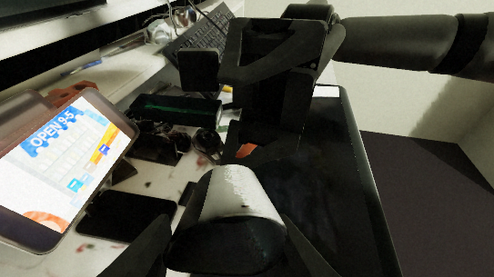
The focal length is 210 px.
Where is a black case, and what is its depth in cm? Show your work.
Location: (177, 114)
Edge pixels: (129, 107), (222, 114)
Size in the image = sqrt((222 - 129)^2 + (114 - 107)^2) = 93 px
Actual size: about 18.5 cm
Depth = focal length * actual size / size in the image = 210 * 18.5 / 93 = 41.8 cm
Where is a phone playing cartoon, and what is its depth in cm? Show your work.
Location: (54, 186)
Edge pixels: (14, 140), (75, 221)
Size in the image = sqrt((75 - 14)^2 + (221 - 140)^2) = 101 px
Actual size: about 8.2 cm
Depth = focal length * actual size / size in the image = 210 * 8.2 / 101 = 17.0 cm
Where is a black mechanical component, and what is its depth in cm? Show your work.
Location: (206, 145)
Edge pixels: (202, 155), (218, 133)
Size in the image = sqrt((218 - 202)^2 + (155 - 133)^2) = 27 px
Actual size: about 4.9 cm
Depth = focal length * actual size / size in the image = 210 * 4.9 / 27 = 38.1 cm
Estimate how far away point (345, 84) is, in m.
1.458
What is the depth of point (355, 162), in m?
0.354
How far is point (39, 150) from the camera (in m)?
0.181
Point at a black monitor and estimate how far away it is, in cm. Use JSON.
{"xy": [5, 12], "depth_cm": 17.4}
